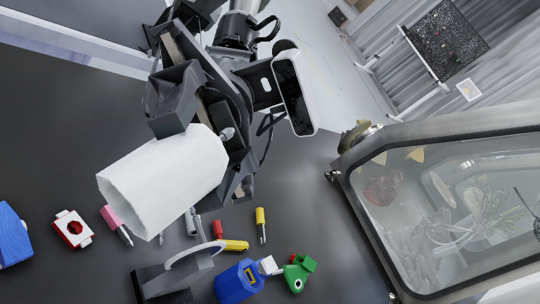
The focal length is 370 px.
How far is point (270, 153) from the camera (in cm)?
96.7
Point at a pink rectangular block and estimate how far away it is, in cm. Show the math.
Pixel: (114, 225)
Edges: (102, 207), (133, 246)
Size in the image = √((133 - 102)² + (246 - 207)²) = 50 px
Actual size ≈ 7.1 cm
Depth = focal length · actual size / size in the image = 370 · 7.1 / 50 = 52.5 cm
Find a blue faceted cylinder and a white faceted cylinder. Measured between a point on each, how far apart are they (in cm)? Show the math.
Blue faceted cylinder: at (247, 283), depth ≈ 56.6 cm
White faceted cylinder: at (149, 200), depth ≈ 20.1 cm
Difference in the image plane ≈ 18.0 cm
Depth difference = 56.6 - 20.1 = 36.5 cm
Distance = √(difference in the image plane² + depth difference²) = √(18.0² + 36.5²) = 40.7 cm
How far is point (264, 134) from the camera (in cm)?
100.2
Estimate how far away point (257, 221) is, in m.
0.761
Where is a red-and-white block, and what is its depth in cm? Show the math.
Pixel: (65, 219)
Edges: (59, 213), (86, 245)
Size in the image = √((86 - 59)² + (245 - 213)²) = 42 px
Actual size ≈ 5.5 cm
Depth = focal length · actual size / size in the image = 370 · 5.5 / 42 = 48.5 cm
